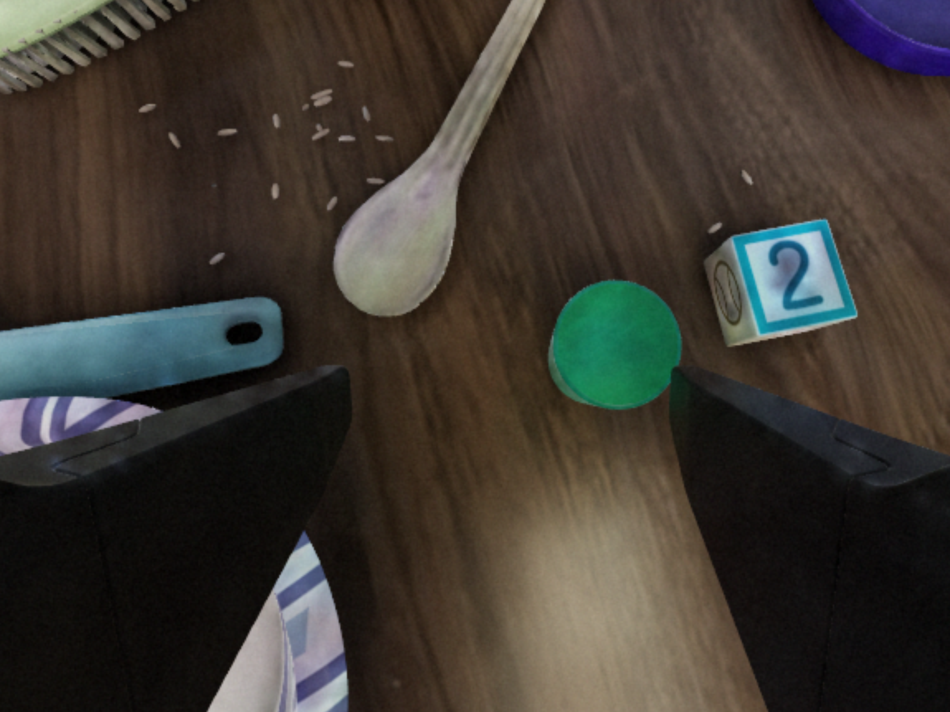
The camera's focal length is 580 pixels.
the green cylinder block at (x=628, y=351)_width ... 1.1 inches
the toy alphabet block at (x=783, y=276)_width ... 1.5 inches
the brush vs the green cylinder block at (x=628, y=351) farther ... The brush
